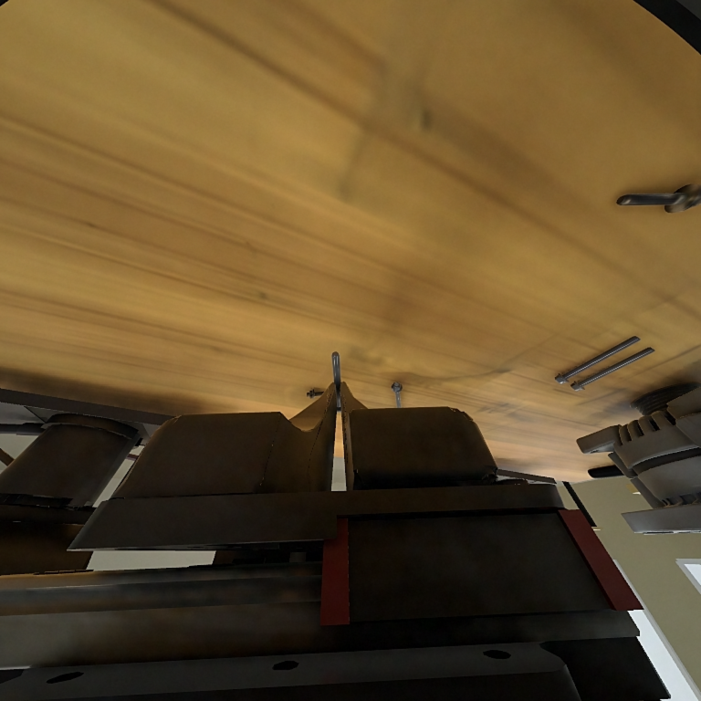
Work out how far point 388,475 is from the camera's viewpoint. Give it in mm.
About 27 millimeters.
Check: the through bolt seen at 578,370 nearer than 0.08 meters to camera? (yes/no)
no
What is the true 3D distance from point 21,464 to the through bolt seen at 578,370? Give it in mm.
About 460 millimeters, straight-line.
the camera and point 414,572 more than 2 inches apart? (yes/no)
no
